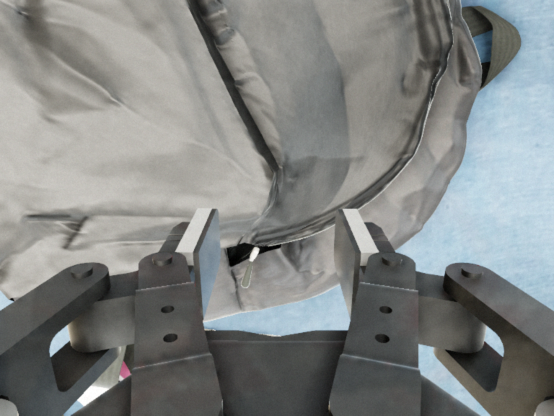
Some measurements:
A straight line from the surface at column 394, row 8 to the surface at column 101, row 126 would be 19 centimetres long.
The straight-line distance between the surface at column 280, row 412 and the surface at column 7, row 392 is 5 centimetres.
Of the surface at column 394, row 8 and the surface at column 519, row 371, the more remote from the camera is the surface at column 394, row 8.
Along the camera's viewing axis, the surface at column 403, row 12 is 26 centimetres out.
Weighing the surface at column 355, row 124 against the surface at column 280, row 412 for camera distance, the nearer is the surface at column 280, row 412.
